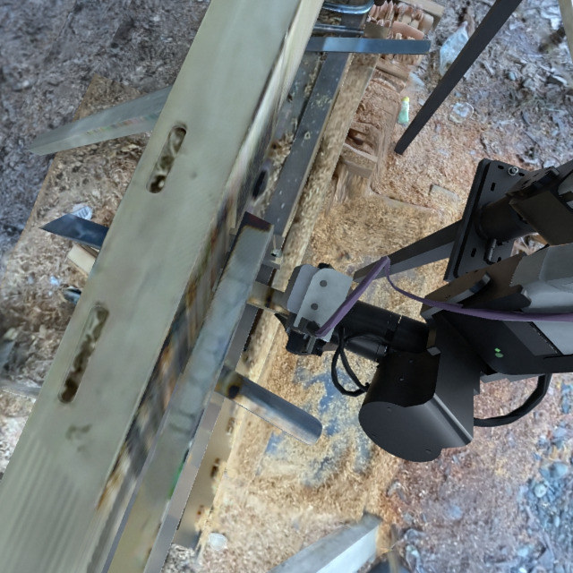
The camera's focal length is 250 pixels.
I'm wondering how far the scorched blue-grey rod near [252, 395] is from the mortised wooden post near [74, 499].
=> Approx. 18.3 cm.
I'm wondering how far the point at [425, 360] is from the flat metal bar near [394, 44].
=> Approx. 52.1 cm.
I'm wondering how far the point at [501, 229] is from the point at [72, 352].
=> Approx. 50.0 cm.
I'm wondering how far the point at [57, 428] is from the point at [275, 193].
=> Approx. 36.1 cm.
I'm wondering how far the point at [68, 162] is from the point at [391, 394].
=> Approx. 163.7 cm.
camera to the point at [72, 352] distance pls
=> Approx. 18.3 cm.
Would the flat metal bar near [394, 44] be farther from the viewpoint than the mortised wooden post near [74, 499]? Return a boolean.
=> True
